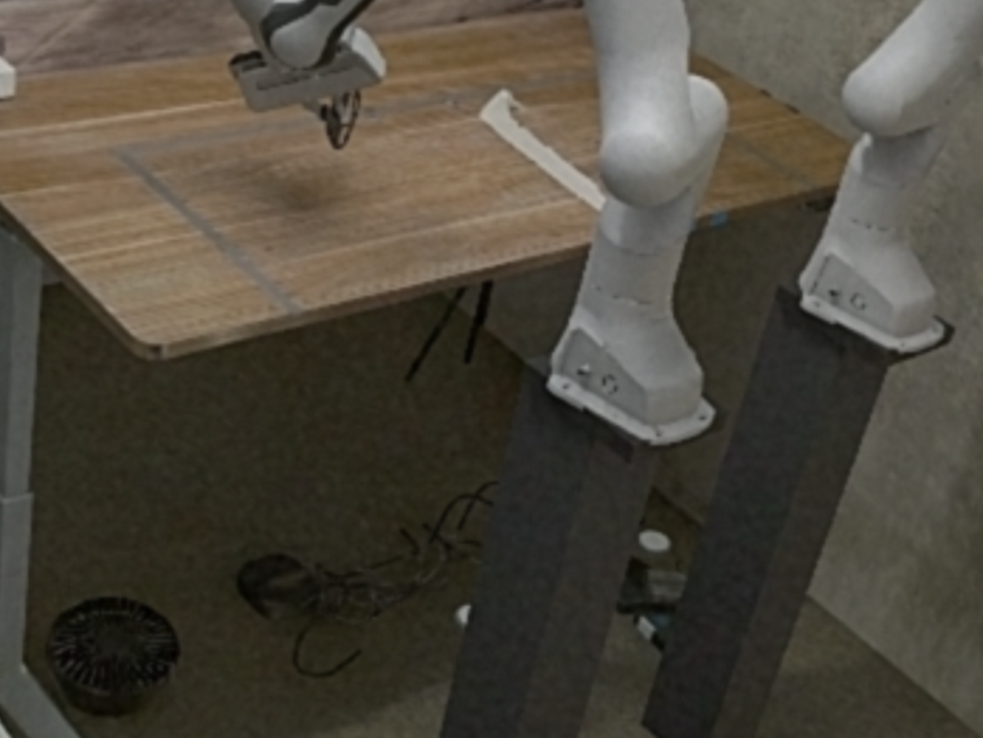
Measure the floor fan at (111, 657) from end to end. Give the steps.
Real span ~ 20.5 cm
Edges: (45, 657), (177, 657)
Span in pixels = 177 - 45 = 132 px
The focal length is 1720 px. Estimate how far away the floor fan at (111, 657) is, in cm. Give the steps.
Depth = focal length * real span / span in pixels = 1720 * 20.5 / 132 = 267.1 cm
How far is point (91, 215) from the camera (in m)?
2.308
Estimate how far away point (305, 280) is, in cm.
228.1
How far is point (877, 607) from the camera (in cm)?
324.9
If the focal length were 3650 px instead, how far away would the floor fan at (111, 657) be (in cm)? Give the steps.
Depth = focal length * real span / span in pixels = 3650 * 20.5 / 132 = 566.9 cm
